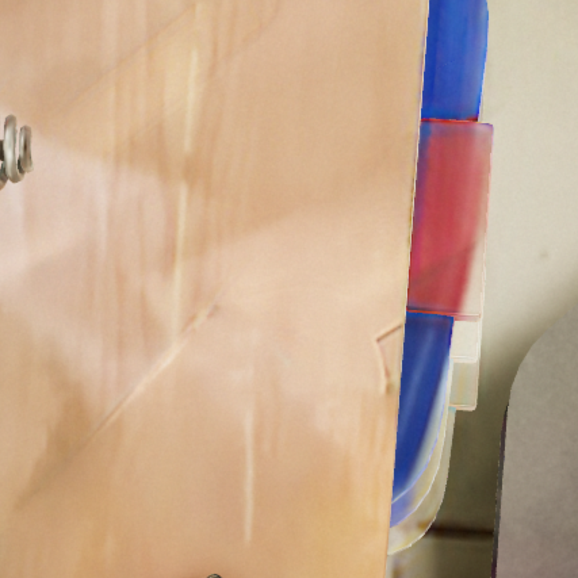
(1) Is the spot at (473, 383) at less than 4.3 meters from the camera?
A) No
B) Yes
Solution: B) Yes
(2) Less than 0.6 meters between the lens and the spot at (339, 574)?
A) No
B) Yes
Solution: A) No
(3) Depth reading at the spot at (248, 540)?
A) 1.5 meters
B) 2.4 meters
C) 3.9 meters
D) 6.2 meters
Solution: A) 1.5 meters
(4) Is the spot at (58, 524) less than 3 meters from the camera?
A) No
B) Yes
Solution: B) Yes
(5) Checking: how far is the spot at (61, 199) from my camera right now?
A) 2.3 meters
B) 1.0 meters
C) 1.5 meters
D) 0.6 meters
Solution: C) 1.5 meters
